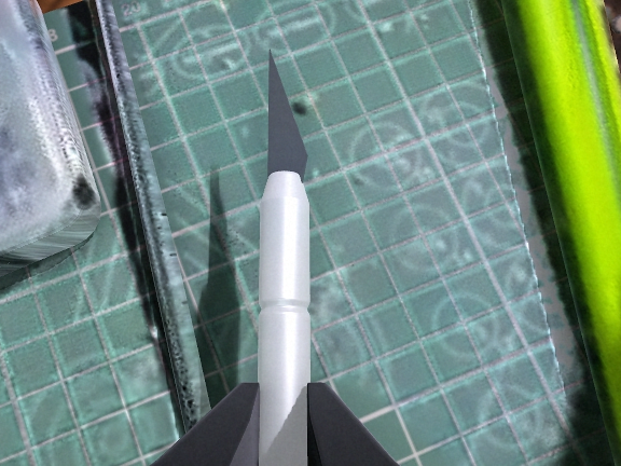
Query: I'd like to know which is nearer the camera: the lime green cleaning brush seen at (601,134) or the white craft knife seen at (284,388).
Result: That's the white craft knife.
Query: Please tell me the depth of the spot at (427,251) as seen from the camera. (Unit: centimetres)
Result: About 13.2 centimeters from the camera.
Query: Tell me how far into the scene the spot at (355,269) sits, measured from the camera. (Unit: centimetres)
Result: I'd estimate 13.1 centimeters.
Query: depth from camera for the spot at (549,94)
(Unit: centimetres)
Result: That's 12.6 centimeters.
